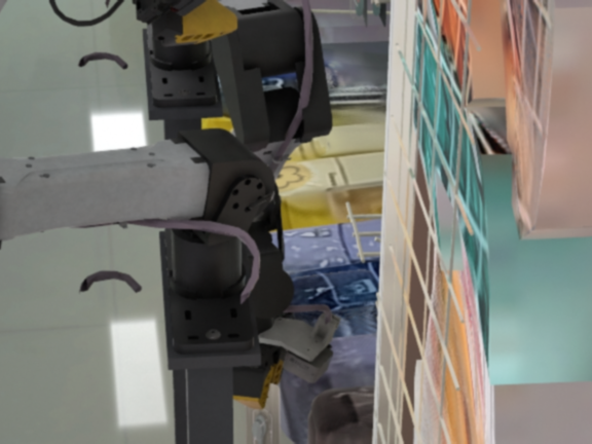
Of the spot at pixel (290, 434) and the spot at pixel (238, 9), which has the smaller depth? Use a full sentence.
For the spot at pixel (290, 434) versus the spot at pixel (238, 9), closer to the camera is the spot at pixel (238, 9).
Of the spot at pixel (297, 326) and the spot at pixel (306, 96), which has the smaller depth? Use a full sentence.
For the spot at pixel (297, 326) versus the spot at pixel (306, 96), closer to the camera is the spot at pixel (306, 96).
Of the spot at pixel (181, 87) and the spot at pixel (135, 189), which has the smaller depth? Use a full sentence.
For the spot at pixel (181, 87) versus the spot at pixel (135, 189), closer to the camera is the spot at pixel (135, 189).
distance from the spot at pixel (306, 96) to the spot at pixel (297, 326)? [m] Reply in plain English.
Straight-line distance, the spot at pixel (306, 96) to the spot at pixel (297, 326): 0.35 m.
